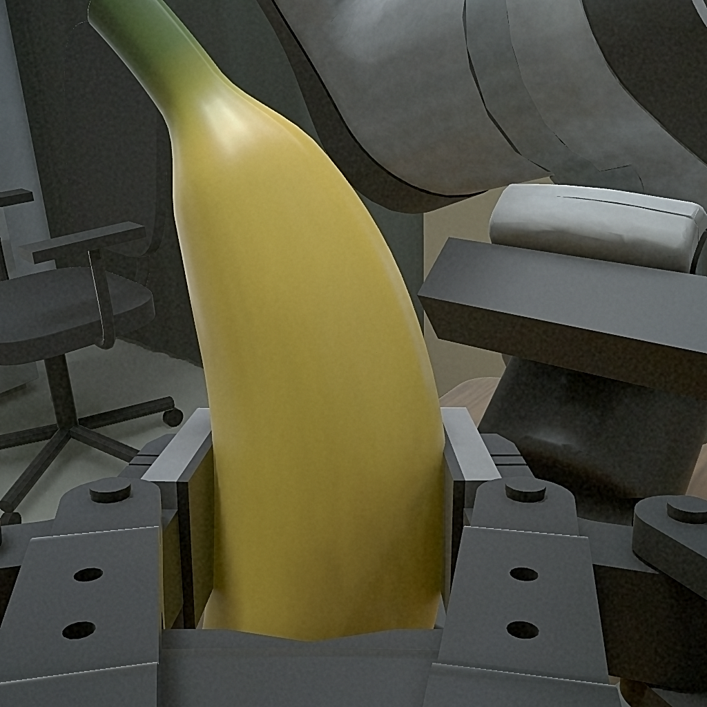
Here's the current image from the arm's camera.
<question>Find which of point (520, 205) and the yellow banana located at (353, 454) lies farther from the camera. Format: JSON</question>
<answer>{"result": "point (520, 205)"}</answer>
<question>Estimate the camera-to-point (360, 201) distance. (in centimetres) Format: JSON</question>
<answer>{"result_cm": 11.7}</answer>
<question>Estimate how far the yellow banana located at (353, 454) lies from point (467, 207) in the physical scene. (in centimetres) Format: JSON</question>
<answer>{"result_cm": 181.2}</answer>
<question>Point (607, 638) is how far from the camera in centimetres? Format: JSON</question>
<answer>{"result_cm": 9.6}</answer>
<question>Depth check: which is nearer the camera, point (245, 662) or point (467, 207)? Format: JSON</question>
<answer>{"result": "point (245, 662)"}</answer>
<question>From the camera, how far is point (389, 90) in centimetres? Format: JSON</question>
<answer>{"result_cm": 31.8}</answer>
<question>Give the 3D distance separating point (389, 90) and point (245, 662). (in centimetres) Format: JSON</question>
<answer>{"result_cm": 28.1}</answer>
